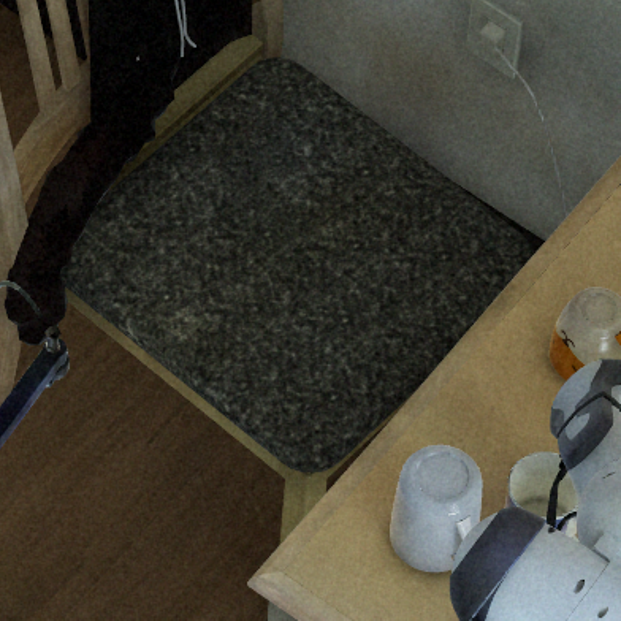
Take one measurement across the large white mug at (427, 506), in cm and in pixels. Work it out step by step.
True size ≈ 8.9 cm
Endpoints: (394, 500), (479, 517)
Size in the image = √((479 - 394)² + (517 - 500)²) = 87 px
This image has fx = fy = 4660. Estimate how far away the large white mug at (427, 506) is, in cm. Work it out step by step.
Distance = focal length · true size / size in the image = 4660 · 8.9 / 87 = 476.7 cm
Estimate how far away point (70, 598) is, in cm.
561.7
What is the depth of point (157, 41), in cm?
538.9
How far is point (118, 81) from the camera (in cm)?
537.5
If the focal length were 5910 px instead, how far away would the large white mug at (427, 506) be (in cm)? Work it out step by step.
Distance = focal length · true size / size in the image = 5910 · 8.9 / 87 = 604.6 cm
